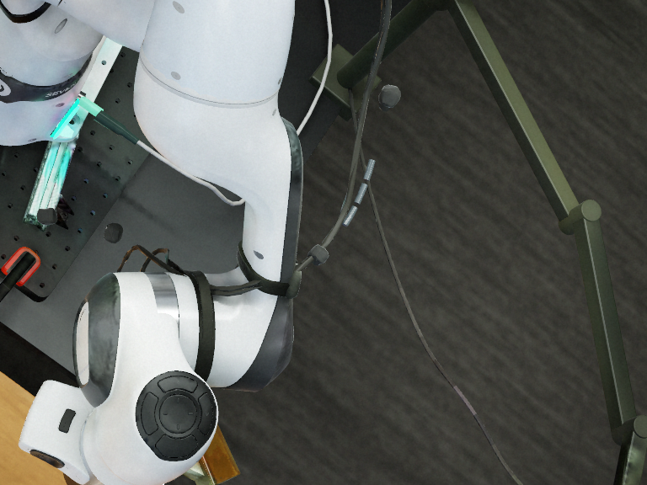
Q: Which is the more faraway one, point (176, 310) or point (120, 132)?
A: point (120, 132)
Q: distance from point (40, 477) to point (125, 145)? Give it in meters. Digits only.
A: 0.38
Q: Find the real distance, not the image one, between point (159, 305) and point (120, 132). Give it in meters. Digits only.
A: 0.50
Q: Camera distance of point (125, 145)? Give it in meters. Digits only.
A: 2.12
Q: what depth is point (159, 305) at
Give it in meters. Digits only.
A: 1.56
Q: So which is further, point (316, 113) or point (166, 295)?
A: point (316, 113)
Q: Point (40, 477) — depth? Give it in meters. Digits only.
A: 1.99
